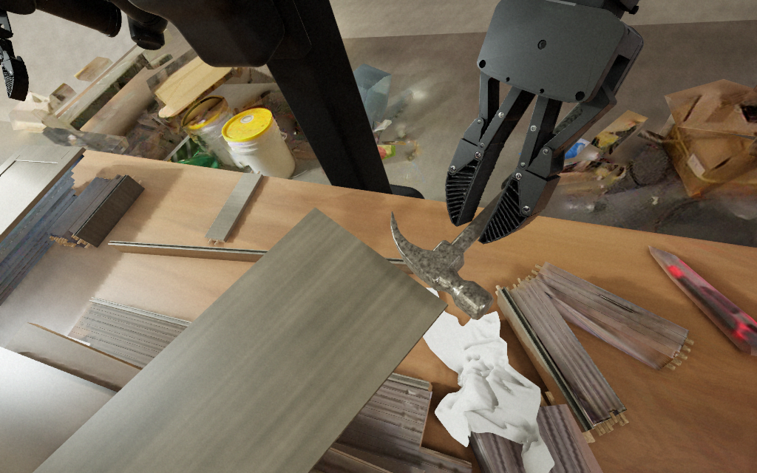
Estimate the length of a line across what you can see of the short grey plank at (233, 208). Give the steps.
Real span ~ 20.9 cm
Opposite edges: (214, 240), (255, 173)
Apparent span = sqrt((255 - 214)**2 + (240 - 173)**2) = 79 px
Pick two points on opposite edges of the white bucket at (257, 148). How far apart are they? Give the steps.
Real span ~ 27.4 cm
Opposite edges: (241, 156), (282, 137)
Apparent span = sqrt((282 - 241)**2 + (156 - 137)**2) = 45 px
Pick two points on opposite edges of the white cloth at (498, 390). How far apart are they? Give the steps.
Real span ~ 13.6 cm
Opposite edges: (439, 402), (535, 384)
Apparent span = sqrt((535 - 439)**2 + (402 - 384)**2) = 98 px
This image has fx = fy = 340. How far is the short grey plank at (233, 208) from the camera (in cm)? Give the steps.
Distance = focal length * real span / apparent span = 340 * 20.9 / 79 = 89.9 cm
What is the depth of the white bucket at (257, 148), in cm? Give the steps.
Distance = focal length * real span / apparent span = 340 * 27.4 / 45 = 207.0 cm
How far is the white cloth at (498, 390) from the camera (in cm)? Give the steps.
Distance = focal length * real span / apparent span = 340 * 13.6 / 98 = 47.2 cm
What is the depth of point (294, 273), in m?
0.411
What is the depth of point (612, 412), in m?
0.436
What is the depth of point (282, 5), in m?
0.678
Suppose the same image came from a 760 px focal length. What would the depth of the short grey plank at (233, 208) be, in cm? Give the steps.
Distance = focal length * real span / apparent span = 760 * 20.9 / 79 = 201.1 cm
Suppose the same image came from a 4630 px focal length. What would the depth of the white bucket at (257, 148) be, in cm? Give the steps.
Distance = focal length * real span / apparent span = 4630 * 27.4 / 45 = 2819.2 cm
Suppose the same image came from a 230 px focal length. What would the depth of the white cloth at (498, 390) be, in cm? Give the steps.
Distance = focal length * real span / apparent span = 230 * 13.6 / 98 = 31.9 cm
